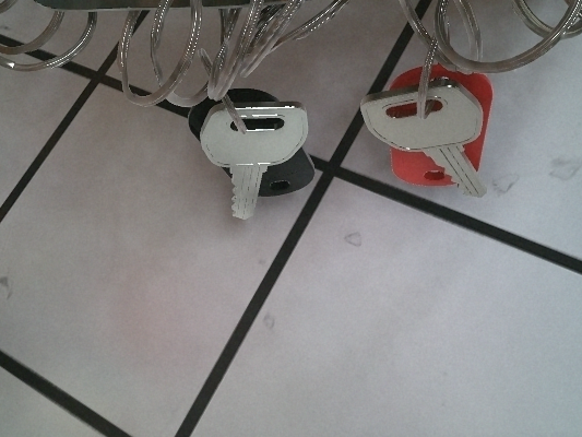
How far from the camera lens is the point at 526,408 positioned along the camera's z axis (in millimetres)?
156

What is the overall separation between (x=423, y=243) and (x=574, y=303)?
0.142 ft

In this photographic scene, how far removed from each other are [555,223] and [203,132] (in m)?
0.10

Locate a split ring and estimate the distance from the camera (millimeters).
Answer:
[158,26], 103 millimeters

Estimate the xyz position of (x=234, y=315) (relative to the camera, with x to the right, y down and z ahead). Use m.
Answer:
(-0.017, 0.029, 0.183)

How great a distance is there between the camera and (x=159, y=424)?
0.575 ft

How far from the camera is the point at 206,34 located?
0.749ft

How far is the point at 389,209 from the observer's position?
18.5 centimetres

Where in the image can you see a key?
(238, 155)

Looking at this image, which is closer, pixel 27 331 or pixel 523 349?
pixel 523 349

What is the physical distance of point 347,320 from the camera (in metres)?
0.17

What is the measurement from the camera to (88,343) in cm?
19.0

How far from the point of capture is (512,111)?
189 millimetres

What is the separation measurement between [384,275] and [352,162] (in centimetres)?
3.9

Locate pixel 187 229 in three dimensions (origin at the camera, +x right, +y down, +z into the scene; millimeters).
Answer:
(-33, 4, 198)

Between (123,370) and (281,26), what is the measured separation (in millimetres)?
131

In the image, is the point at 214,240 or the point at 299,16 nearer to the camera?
the point at 214,240

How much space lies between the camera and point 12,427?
7.28 inches
